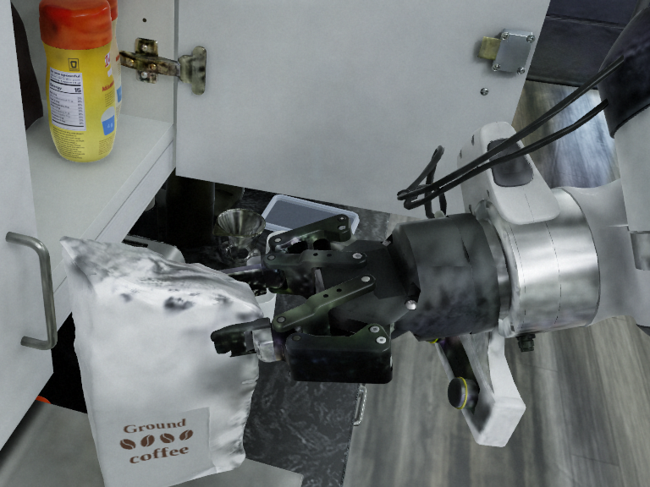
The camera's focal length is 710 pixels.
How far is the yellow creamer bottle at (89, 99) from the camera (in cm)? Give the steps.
True size ~ 7.2 cm
Edge pixels: (47, 103), (115, 98)
Apparent size = sqrt((115 - 47)**2 + (103 - 98)**2) = 68 px
Distance from the camera = focal length * true size / apparent size = 710 * 7.2 / 68 = 75.2 cm
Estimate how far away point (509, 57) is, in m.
0.749
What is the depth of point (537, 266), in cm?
40.2
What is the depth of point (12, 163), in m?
0.490
